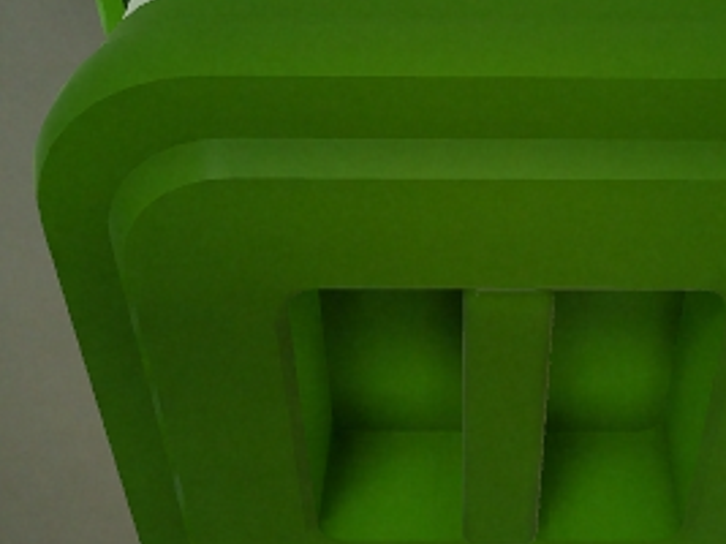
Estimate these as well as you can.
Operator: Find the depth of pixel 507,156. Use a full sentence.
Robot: The picture puts pixel 507,156 at a depth of 9.0 centimeters.
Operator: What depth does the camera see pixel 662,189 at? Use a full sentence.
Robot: In camera coordinates, pixel 662,189 has a depth of 8.9 centimeters.
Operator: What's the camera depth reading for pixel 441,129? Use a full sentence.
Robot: The picture puts pixel 441,129 at a depth of 9.0 centimeters.
